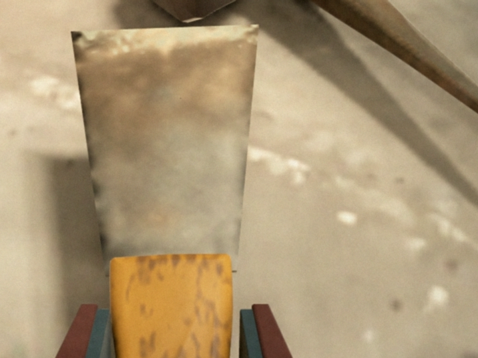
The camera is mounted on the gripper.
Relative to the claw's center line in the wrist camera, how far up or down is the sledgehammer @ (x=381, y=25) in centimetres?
Up 7.1 centimetres
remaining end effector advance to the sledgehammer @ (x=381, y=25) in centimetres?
~10.9 centimetres
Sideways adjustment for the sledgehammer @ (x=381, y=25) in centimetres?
Right 7.2 centimetres
